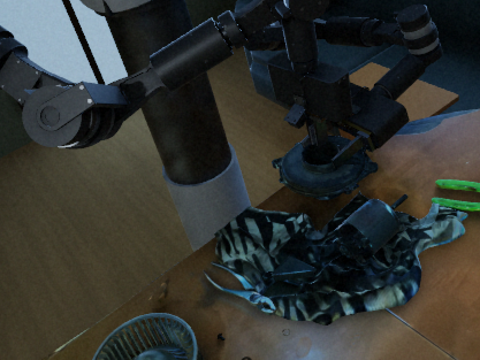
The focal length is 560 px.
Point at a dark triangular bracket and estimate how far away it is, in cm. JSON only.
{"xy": [289, 266], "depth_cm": 87.7}
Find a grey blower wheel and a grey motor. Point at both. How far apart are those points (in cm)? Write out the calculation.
Grey blower wheel: pixel (176, 352), depth ≈ 81.8 cm
Grey motor: pixel (364, 227), depth ≈ 84.4 cm
Gap across the image ≈ 33.1 cm
Depth gap = 84.4 − 81.8 = 2.6 cm
Straight-line distance = √(gap across the image² + depth gap²) = √(33.1² + 2.6²) = 33.2 cm
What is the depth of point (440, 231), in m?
0.88
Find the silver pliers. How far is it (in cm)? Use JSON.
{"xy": [256, 297], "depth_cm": 86.4}
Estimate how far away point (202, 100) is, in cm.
117.1
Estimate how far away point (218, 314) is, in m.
0.87
